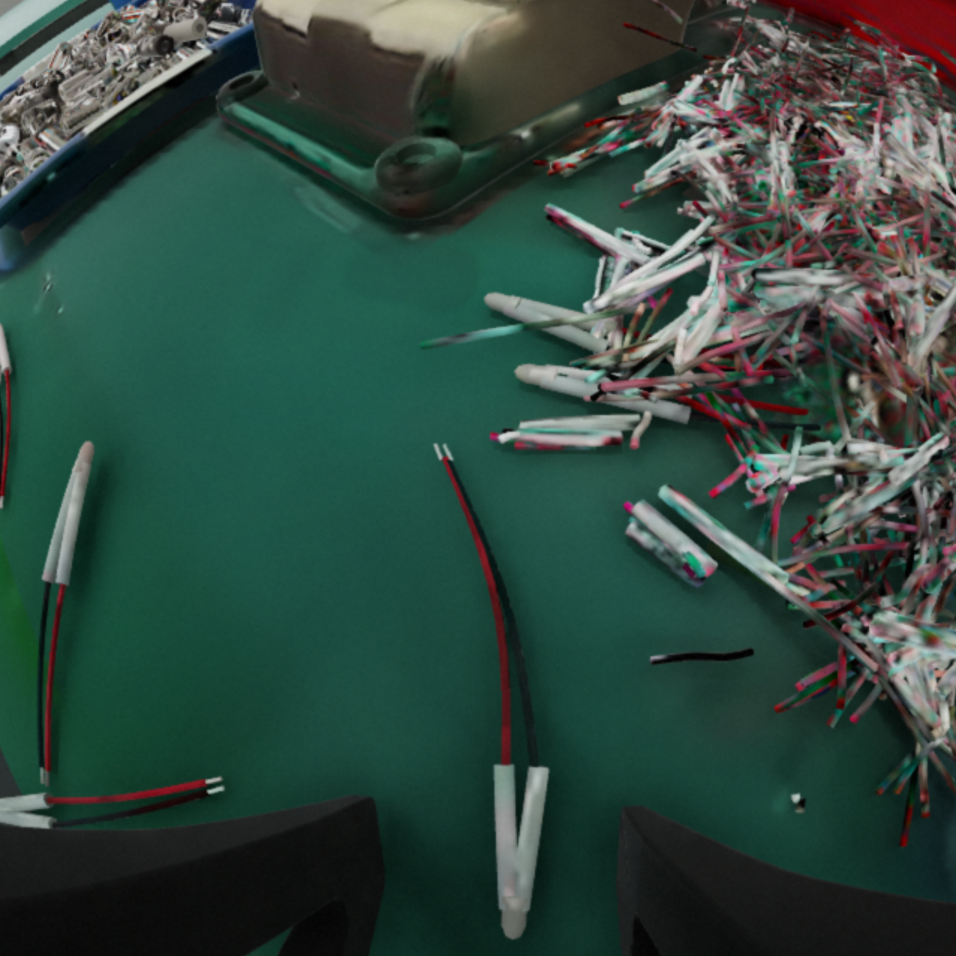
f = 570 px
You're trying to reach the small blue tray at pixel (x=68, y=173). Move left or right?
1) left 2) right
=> 1)
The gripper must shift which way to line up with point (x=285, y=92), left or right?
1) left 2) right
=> 1)
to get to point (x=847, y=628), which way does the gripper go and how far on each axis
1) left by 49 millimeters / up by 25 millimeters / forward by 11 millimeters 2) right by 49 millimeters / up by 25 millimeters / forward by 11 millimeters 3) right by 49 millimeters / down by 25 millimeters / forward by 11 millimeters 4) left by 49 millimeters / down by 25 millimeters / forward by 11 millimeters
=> 2)
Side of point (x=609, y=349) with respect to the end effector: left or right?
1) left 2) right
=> 2)
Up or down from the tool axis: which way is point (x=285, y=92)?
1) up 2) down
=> 1)
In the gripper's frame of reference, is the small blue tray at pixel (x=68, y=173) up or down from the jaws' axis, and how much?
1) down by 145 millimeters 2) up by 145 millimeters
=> 2)
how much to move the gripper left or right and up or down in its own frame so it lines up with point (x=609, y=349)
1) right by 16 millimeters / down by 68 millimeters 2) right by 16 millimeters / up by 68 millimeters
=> 2)
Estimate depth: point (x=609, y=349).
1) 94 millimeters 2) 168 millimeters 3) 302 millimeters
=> 1)
